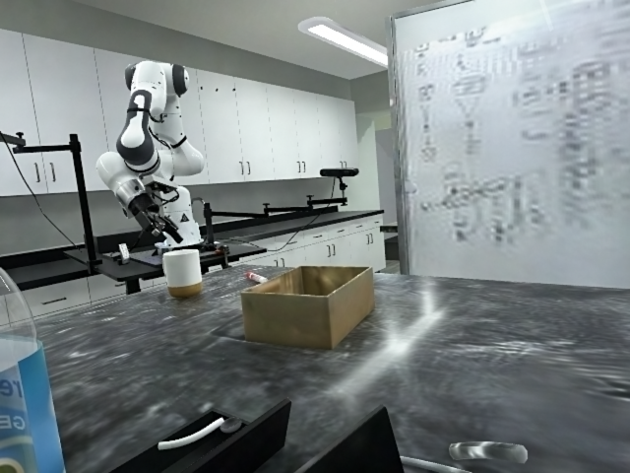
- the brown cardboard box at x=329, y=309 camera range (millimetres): 639
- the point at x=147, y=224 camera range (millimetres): 1161
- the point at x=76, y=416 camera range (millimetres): 509
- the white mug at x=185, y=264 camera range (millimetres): 1051
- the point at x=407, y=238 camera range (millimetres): 1833
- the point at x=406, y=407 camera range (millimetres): 465
